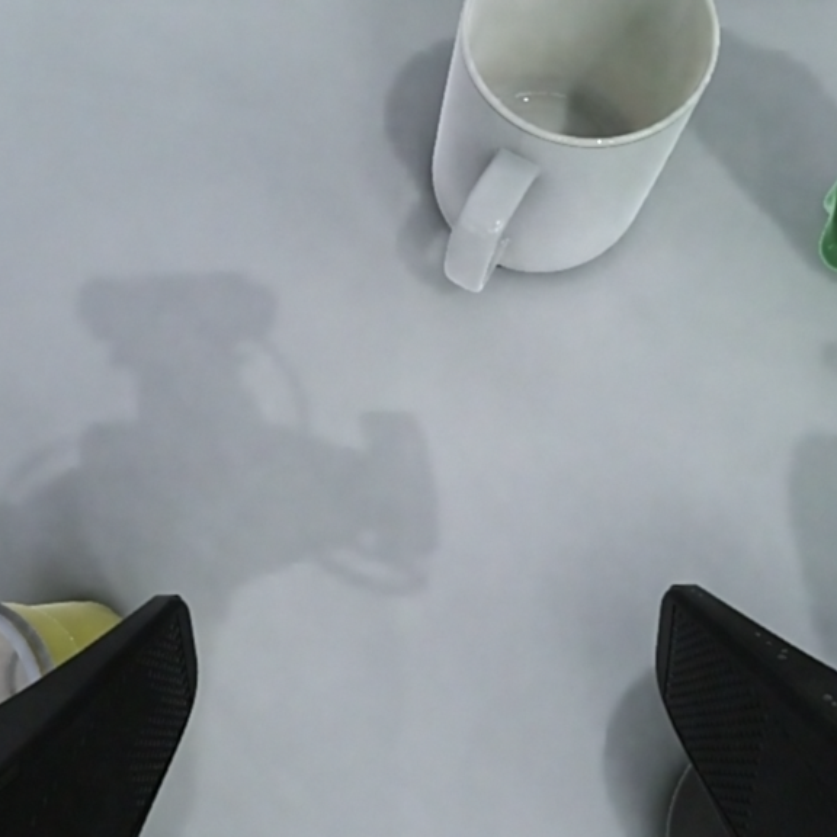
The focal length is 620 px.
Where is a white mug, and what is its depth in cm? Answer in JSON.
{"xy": [547, 95], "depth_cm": 28.7}
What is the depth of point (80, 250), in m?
0.287
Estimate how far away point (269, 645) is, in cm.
25.5
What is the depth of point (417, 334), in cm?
27.6
